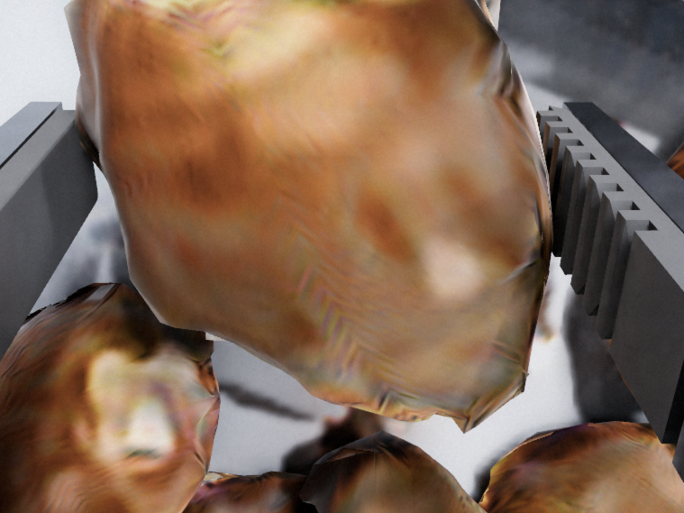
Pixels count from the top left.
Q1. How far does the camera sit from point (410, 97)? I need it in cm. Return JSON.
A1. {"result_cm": 6.8}

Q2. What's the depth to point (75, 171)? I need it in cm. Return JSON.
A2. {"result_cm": 8.7}

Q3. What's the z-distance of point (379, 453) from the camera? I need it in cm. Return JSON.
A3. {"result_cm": 11.3}

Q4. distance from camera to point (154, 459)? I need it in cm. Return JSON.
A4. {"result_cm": 11.2}

